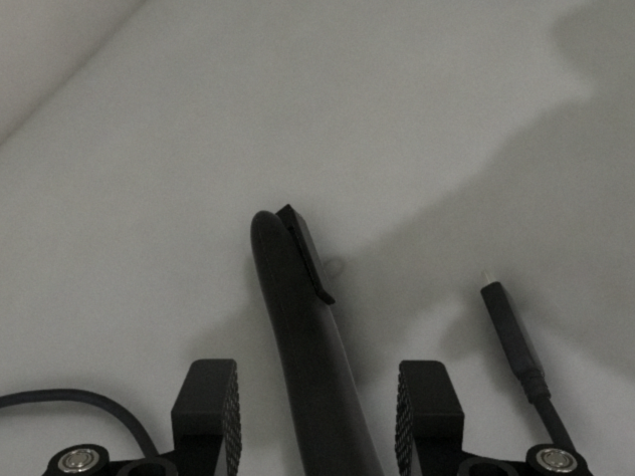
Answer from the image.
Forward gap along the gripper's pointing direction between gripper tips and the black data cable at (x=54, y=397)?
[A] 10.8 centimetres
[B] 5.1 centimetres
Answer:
[A] 10.8 centimetres
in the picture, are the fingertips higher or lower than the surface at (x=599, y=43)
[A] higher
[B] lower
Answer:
[B] lower
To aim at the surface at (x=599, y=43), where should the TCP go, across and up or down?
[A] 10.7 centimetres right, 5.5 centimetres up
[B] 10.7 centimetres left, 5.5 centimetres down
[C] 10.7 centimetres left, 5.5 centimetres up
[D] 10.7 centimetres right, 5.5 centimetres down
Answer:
[A] 10.7 centimetres right, 5.5 centimetres up
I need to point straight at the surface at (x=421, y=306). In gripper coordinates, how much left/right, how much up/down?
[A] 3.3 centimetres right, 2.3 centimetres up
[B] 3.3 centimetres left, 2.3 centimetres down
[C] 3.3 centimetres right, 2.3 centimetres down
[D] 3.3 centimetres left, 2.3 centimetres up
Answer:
[C] 3.3 centimetres right, 2.3 centimetres down
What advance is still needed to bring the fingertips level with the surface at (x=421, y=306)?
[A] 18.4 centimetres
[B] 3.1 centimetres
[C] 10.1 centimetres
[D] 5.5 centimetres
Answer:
[C] 10.1 centimetres
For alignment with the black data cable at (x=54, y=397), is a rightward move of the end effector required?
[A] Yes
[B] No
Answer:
[B] No
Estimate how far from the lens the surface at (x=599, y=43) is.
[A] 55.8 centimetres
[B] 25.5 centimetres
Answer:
[B] 25.5 centimetres
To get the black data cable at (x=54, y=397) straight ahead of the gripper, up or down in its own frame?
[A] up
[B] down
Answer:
[B] down
